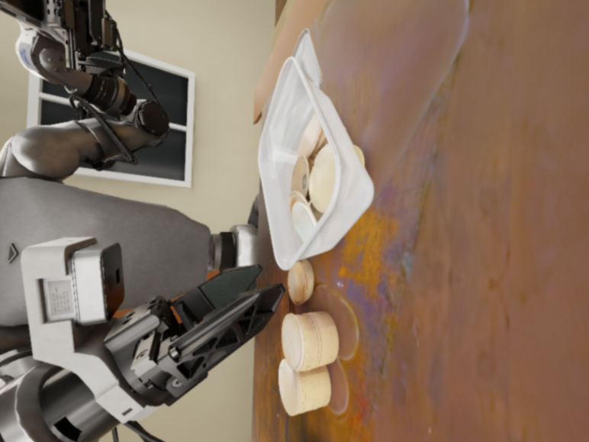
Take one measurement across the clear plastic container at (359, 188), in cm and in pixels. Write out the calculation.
True size ≈ 16.3 cm
Edges: (295, 58), (329, 250)
Size in the image = sqrt((329 - 295)^2 + (250 - 58)^2) = 195 px
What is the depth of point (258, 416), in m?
0.426
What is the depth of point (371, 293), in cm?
18.0
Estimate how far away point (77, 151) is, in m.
0.371
